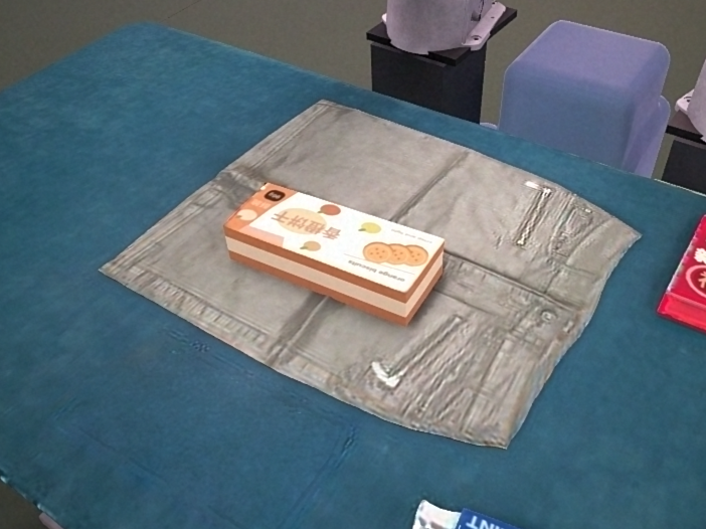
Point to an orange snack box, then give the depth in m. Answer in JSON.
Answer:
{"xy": [393, 254], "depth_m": 0.745}

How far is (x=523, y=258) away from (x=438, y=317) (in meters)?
0.131

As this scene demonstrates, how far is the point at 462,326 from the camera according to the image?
0.738 m

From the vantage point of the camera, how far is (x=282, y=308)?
768 mm

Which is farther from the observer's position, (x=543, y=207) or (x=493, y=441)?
(x=543, y=207)

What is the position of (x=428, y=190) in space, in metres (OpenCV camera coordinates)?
(0.094, -0.092, 0.896)

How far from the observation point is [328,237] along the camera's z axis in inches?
30.28

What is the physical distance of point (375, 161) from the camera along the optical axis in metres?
0.949

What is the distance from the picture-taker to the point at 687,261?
30.80 inches

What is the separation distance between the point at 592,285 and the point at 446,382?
8.21 inches

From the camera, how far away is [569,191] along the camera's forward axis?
2.917 ft

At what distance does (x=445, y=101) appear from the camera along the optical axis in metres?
1.179

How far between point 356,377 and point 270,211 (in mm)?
221

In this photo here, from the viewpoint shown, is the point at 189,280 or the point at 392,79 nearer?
the point at 189,280

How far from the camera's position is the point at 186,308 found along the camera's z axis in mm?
775

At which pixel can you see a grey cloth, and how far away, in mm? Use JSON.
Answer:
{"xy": [545, 270], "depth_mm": 791}

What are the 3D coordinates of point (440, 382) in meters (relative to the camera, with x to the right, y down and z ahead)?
(0.084, 0.113, 0.689)

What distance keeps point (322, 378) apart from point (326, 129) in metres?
0.429

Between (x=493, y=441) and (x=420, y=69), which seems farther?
(x=420, y=69)
